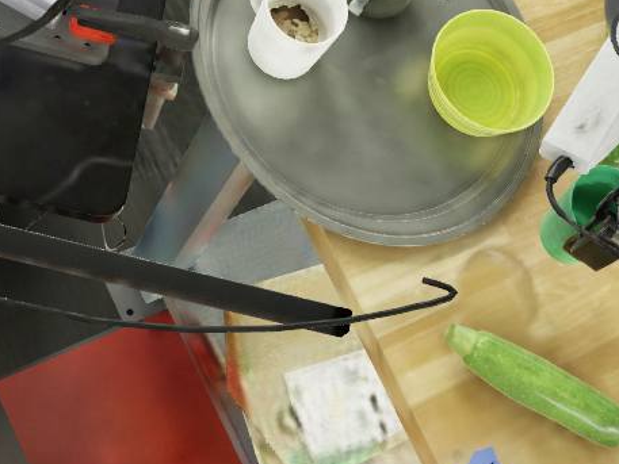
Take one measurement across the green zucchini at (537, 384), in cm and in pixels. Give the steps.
True span ≈ 4.4 cm
Edges: (526, 406), (550, 362)
Span in pixels = √((550 − 526)² + (406 − 362)²) = 50 px
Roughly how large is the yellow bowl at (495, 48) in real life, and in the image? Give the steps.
True span ≈ 12.1 cm
Edges: (491, 9), (491, 136)
Span in pixels = 136 − 9 = 127 px
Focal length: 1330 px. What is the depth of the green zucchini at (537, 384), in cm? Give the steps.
Depth = focal length × true span ÷ span in pixels = 1330 × 4.4 ÷ 50 = 117.0 cm
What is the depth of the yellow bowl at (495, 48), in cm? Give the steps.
Depth = focal length × true span ÷ span in pixels = 1330 × 12.1 ÷ 127 = 126.7 cm
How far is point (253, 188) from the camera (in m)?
1.975
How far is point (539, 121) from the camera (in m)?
1.248
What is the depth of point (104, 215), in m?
1.101
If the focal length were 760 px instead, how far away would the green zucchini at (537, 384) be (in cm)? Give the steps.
Depth = focal length × true span ÷ span in pixels = 760 × 4.4 ÷ 50 = 66.9 cm
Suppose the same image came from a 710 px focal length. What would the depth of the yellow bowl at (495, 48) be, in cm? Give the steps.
Depth = focal length × true span ÷ span in pixels = 710 × 12.1 ÷ 127 = 67.6 cm
